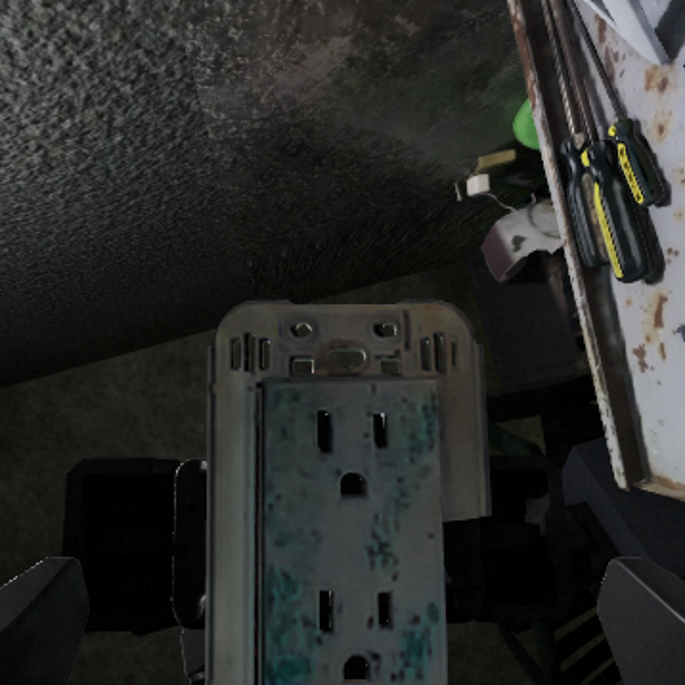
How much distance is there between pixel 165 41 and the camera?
425 mm

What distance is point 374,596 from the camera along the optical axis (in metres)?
0.11

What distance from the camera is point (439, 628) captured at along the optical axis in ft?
0.36

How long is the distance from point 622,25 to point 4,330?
1.24 m

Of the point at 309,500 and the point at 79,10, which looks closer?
the point at 309,500

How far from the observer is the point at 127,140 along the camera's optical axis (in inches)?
21.44

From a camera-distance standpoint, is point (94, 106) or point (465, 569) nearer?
point (465, 569)

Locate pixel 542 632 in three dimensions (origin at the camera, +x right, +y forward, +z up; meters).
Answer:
(0.252, 0.656, -0.373)

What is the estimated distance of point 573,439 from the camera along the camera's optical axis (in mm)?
1014

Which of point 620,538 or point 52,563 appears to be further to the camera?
point 620,538

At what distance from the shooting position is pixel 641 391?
1.339 feet

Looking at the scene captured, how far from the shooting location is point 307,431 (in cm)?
11.9

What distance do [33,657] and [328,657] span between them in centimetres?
6.7

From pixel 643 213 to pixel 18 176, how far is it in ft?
1.76

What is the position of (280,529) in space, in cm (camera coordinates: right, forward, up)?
(-1.4, 11.3, -4.1)

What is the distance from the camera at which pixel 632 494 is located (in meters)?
0.48

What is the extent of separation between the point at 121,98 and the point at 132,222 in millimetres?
313
